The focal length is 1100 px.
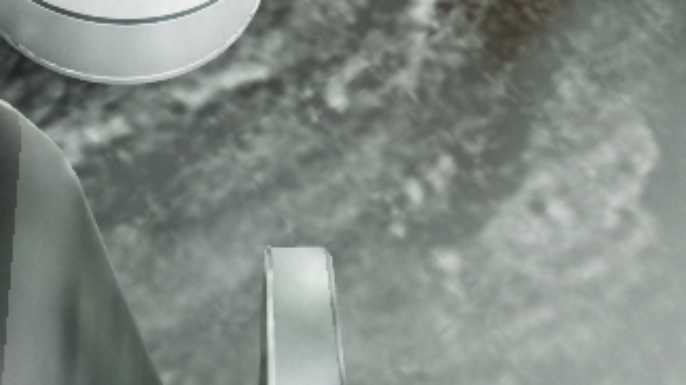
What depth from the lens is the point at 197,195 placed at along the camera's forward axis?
257mm

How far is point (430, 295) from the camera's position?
0.26 metres

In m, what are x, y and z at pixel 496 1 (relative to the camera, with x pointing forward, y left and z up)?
(0.300, -0.041, 0.052)

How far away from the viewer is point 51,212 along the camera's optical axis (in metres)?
0.07

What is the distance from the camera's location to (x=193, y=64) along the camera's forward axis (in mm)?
269

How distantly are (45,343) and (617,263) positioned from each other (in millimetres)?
219

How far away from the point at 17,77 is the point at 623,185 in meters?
0.15

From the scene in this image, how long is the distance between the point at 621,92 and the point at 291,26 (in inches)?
3.45

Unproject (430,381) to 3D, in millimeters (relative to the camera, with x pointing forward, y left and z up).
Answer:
(249, -19, -42)

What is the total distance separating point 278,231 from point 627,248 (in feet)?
0.28

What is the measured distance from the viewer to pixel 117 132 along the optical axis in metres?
0.26

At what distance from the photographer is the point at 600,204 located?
0.913 ft

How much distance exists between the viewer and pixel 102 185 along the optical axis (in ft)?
0.83

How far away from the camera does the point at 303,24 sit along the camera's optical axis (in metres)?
0.28

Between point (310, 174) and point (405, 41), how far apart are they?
0.05 metres

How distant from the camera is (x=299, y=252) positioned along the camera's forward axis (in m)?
0.11

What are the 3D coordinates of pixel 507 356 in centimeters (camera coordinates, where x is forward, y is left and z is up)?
(25.5, -3.7, -3.7)
